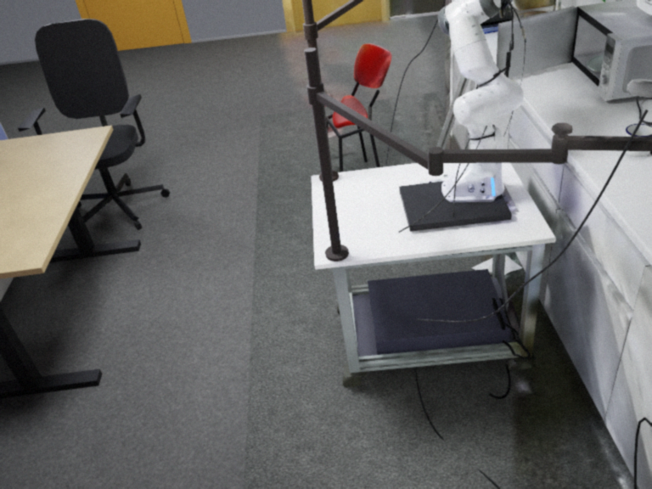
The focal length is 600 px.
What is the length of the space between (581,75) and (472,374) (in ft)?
4.511

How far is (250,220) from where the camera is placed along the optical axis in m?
3.633

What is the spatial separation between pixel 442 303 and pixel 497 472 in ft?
2.315

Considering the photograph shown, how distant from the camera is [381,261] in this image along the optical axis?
2023 millimetres

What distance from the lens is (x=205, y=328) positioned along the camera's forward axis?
2928 mm

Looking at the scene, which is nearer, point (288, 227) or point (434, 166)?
point (434, 166)

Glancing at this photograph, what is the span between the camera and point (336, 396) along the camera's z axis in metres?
2.511

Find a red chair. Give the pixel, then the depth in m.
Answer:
[368, 66], 3.528 m

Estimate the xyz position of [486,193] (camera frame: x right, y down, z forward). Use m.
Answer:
(0.571, -0.180, 2.157)

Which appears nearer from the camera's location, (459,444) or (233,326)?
(459,444)

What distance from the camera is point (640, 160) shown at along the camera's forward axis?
6.673 feet

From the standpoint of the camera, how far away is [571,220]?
2.196m

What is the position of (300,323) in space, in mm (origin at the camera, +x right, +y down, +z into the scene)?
(-119, 377, 2876)

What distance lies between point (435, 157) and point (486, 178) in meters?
0.899

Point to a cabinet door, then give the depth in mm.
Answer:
(575, 276), 2223 mm

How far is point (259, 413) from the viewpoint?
248.3 centimetres

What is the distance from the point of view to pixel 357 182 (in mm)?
2428

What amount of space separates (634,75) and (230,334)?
2030 mm

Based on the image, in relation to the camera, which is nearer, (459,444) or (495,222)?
(495,222)

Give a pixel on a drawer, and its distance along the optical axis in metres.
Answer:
[598,223], 1.975 metres
